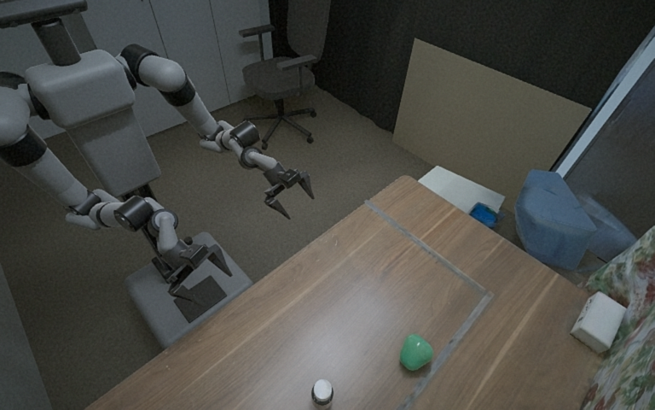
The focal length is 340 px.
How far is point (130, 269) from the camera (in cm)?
192.1
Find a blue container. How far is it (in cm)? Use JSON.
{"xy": [558, 221], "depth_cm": 168.8}
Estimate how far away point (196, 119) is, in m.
1.021
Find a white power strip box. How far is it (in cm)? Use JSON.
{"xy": [608, 313], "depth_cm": 85.9}
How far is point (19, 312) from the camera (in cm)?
173.6
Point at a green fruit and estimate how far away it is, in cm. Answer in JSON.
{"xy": [420, 349], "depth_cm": 76.0}
